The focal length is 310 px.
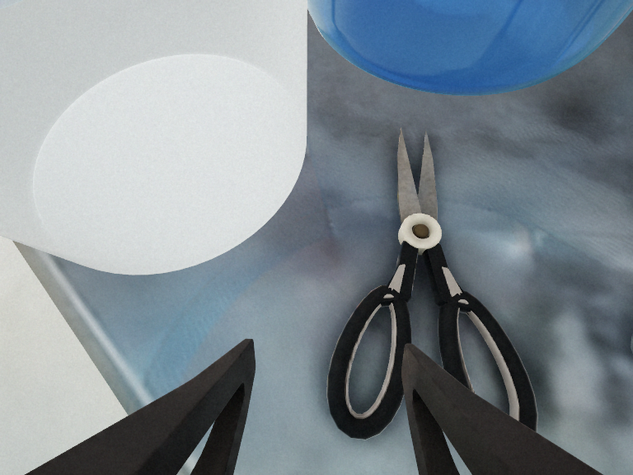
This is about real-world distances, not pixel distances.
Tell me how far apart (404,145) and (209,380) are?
203 mm

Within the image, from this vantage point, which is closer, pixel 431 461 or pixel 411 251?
pixel 431 461

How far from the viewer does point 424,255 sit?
0.194 metres

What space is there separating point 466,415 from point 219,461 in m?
0.068

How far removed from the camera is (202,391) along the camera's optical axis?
0.074 m

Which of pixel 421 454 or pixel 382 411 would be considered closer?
pixel 421 454

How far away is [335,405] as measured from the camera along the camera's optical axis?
0.158 metres

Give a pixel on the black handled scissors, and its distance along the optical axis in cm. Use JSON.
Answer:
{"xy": [453, 301], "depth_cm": 17.8}

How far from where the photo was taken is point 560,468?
0.051m

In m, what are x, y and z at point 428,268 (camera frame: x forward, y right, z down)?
(0.191, 0.068, 0.019)

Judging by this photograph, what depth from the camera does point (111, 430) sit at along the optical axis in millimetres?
58

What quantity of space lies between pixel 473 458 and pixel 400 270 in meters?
0.129

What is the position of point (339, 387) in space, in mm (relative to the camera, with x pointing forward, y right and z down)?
(162, 12, 77)

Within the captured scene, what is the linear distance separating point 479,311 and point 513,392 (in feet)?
0.139

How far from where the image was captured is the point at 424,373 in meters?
0.088

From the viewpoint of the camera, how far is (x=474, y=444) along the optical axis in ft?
0.200

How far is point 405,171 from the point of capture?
0.219 metres
